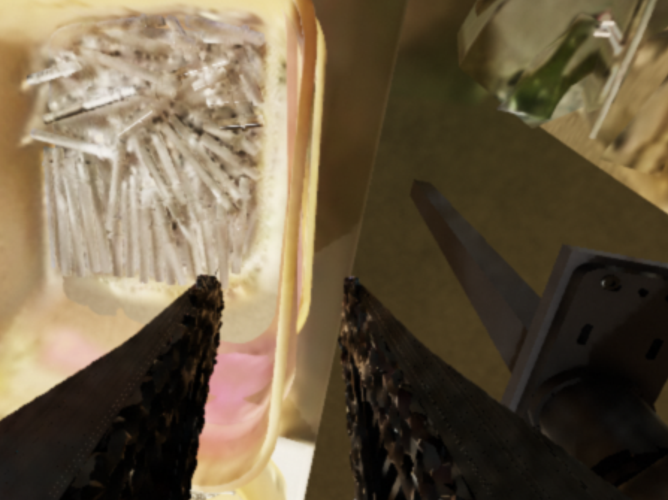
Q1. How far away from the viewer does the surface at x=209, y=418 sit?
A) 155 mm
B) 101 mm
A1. A) 155 mm

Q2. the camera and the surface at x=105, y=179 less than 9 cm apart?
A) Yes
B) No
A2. B) No

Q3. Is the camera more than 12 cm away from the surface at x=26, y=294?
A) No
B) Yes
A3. B) Yes

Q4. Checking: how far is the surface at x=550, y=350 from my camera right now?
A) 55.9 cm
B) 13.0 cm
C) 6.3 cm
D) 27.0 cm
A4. D) 27.0 cm

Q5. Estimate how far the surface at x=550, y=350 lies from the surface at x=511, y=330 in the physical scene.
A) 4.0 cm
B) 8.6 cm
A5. B) 8.6 cm

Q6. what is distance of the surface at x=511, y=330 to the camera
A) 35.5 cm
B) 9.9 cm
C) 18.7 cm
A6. A) 35.5 cm

